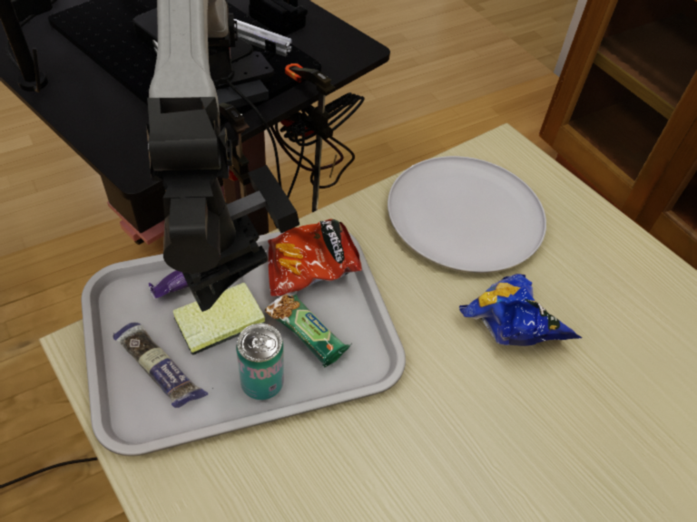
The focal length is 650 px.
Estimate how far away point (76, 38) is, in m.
1.204
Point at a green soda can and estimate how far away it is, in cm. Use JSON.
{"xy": [268, 366], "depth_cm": 78.0}
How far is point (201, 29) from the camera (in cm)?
65.9
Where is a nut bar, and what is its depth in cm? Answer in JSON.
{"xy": [153, 362], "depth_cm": 85.2}
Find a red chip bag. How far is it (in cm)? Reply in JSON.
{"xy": [303, 248], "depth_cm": 94.9}
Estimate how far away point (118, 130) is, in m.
1.071
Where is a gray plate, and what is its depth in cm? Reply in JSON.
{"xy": [481, 214], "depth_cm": 109.5}
